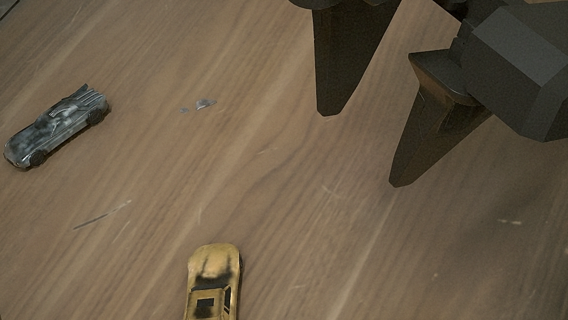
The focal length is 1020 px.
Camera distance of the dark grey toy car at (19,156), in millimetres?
approx. 648 millimeters
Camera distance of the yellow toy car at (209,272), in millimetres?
approx. 545 millimeters
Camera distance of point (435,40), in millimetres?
approx. 676 millimeters
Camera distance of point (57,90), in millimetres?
approx. 710 millimeters
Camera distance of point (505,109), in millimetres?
approx. 327 millimeters
